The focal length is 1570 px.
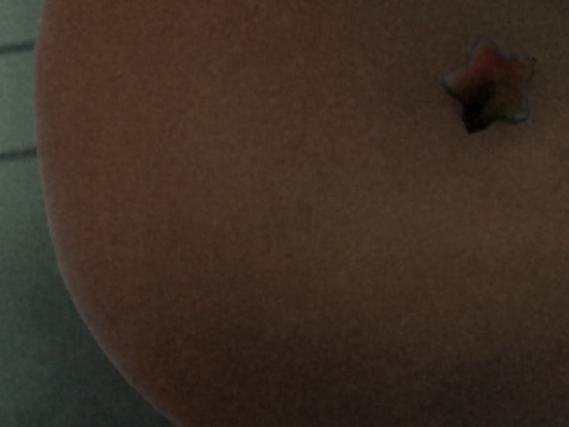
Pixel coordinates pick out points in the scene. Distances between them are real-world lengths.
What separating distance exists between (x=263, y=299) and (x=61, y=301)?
0.203 feet

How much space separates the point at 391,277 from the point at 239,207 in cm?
1.4

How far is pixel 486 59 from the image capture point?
128 mm

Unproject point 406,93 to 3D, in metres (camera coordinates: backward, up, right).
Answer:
(-0.129, 0.010, 0.010)

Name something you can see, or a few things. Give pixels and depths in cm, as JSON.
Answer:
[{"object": "orange", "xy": [351, 46], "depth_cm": 12.9}]

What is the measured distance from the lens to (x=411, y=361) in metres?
0.13

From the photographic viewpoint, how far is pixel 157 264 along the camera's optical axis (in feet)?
0.44

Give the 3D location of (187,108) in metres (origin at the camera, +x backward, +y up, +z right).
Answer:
(-0.132, 0.009, -0.008)

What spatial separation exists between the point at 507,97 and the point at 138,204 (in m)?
0.03

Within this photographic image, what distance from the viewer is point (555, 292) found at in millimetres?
129

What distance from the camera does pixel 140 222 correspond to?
135 millimetres

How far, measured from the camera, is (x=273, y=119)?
13.0 centimetres

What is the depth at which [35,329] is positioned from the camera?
188mm

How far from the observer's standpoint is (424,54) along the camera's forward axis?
130 millimetres
